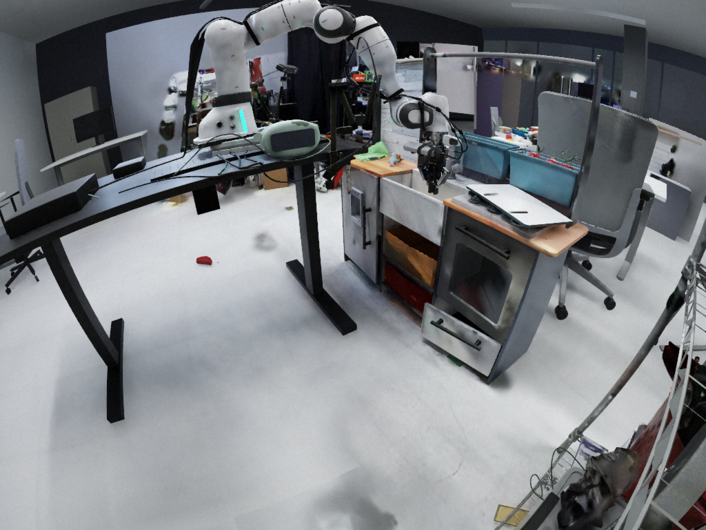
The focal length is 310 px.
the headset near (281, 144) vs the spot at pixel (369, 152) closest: The headset near (281, 144).
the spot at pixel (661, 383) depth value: 82 cm.
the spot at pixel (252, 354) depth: 115 cm.
